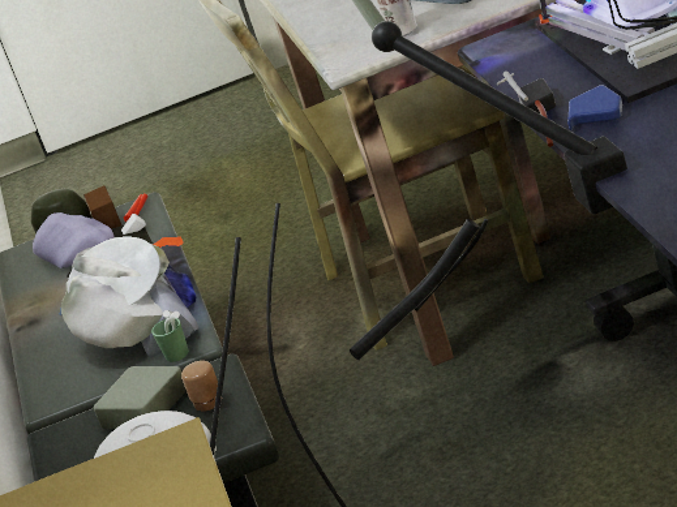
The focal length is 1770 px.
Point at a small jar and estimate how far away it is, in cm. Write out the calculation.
Location: (197, 385)
Edge pixels: (193, 362), (210, 408)
Span in pixels = sqrt((210 - 193)^2 + (408 - 362)^2) = 49 px
Actual span ≈ 9.1 cm
Distance = focal length * actual span / span in pixels = 1770 * 9.1 / 49 = 328.7 cm
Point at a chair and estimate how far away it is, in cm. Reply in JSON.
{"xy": [339, 158], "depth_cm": 395.0}
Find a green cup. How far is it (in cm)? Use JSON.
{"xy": [175, 351], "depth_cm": 340.6}
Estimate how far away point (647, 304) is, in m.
3.897
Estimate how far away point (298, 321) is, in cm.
428.8
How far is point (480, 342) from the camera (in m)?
3.970
